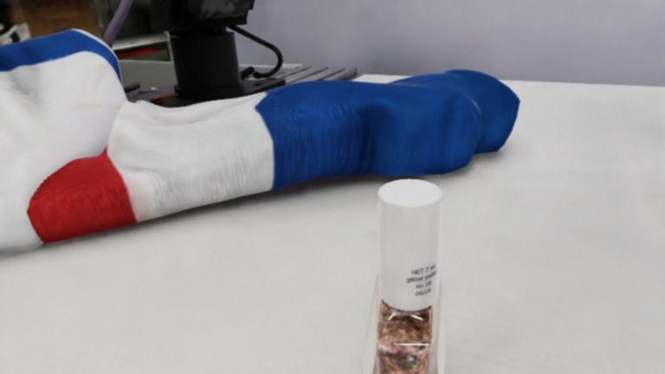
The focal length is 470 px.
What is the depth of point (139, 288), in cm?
19.5
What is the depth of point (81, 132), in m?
0.27
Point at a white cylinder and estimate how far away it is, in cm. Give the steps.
Position in the image: (400, 236)
Endpoints: (409, 179), (409, 310)
Size in the image = 310 - 179 = 131 px
Real size ≈ 3.3 cm
Depth = focal length × real size / size in the image = 470 × 3.3 / 131 = 11.8 cm
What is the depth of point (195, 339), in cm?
16.6
